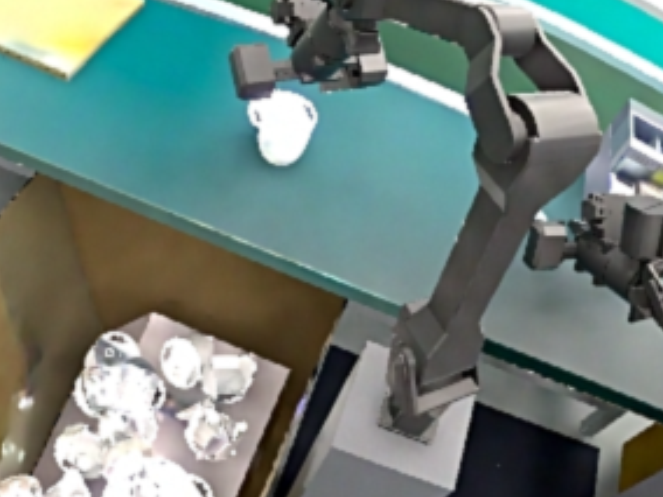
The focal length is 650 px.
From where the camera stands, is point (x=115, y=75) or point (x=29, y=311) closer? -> point (x=115, y=75)
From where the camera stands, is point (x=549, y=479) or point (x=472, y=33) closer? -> point (x=472, y=33)
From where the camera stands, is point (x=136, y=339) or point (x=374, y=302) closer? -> point (x=374, y=302)
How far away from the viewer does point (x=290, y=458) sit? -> 138.0 cm
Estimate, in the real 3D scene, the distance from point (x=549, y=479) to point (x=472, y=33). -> 133.4 cm
